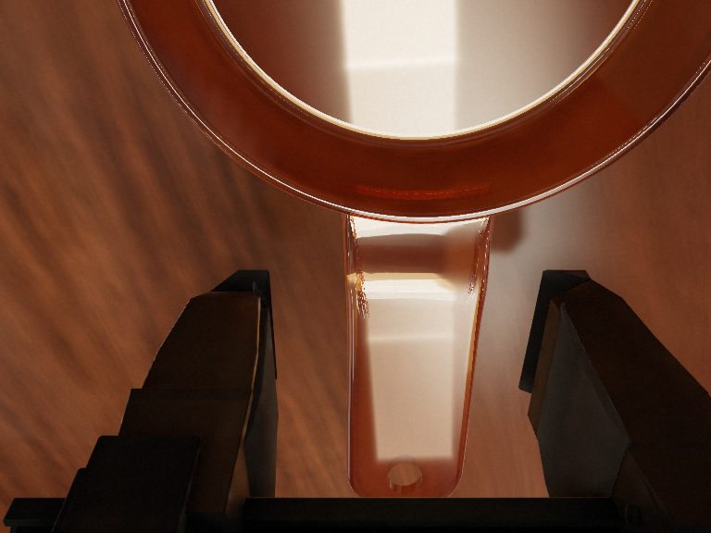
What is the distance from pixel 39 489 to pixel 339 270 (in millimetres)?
104

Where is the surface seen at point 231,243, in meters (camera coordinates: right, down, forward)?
(-0.024, -0.004, 0.132)

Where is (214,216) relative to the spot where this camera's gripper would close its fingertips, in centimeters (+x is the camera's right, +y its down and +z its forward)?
(-3.5, -2.1, 1.4)

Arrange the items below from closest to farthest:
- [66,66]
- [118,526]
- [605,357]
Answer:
[118,526]
[605,357]
[66,66]

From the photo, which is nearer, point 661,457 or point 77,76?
point 661,457

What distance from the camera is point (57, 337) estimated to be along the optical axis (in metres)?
0.145

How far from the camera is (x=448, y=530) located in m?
0.079

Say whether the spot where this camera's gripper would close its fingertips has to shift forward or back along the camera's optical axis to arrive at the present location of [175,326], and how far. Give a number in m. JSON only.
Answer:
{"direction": "back", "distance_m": 0.021}

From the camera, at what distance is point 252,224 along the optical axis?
0.129m

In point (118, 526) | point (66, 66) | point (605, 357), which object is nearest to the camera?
point (118, 526)

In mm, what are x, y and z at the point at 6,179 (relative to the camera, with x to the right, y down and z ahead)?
(-65, -16, 125)

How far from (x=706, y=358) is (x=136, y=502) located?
0.126 metres

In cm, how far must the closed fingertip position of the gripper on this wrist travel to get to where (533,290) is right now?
3.7

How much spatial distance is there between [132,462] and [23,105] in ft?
0.244

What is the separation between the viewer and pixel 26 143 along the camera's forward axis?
0.121 meters

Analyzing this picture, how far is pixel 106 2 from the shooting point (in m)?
0.108

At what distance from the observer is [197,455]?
75mm

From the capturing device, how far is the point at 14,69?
11.4 centimetres

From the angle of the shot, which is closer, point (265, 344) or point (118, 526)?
point (118, 526)

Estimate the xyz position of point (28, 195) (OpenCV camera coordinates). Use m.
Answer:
(-0.062, -0.013, 0.127)

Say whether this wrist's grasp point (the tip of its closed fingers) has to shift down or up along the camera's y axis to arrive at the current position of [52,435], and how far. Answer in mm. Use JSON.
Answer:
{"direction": "down", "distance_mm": 30}

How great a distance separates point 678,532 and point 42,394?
137 millimetres

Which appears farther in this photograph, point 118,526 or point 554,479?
point 554,479

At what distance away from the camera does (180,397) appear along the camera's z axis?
83 millimetres

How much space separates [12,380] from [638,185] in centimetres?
14.0

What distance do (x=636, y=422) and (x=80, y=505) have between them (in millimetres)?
63

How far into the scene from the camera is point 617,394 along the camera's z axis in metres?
0.083
